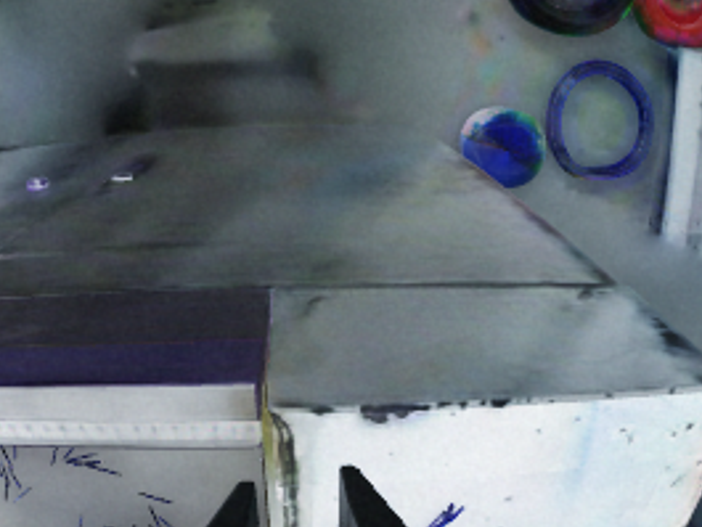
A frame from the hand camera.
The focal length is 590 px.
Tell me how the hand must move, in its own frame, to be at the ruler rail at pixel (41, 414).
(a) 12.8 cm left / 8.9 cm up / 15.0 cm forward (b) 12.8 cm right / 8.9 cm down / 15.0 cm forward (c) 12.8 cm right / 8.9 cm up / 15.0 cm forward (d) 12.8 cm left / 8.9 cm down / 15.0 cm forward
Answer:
d
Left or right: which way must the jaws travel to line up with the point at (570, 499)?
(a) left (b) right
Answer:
b
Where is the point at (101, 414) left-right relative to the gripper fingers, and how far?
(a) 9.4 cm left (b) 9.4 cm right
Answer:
a
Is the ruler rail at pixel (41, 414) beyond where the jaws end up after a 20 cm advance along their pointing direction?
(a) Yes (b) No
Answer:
b
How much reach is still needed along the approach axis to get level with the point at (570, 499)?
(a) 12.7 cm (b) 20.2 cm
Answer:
a
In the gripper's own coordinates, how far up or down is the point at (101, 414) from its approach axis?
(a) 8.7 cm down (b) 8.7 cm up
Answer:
a
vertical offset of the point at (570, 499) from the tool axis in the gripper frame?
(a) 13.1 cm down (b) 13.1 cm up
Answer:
a
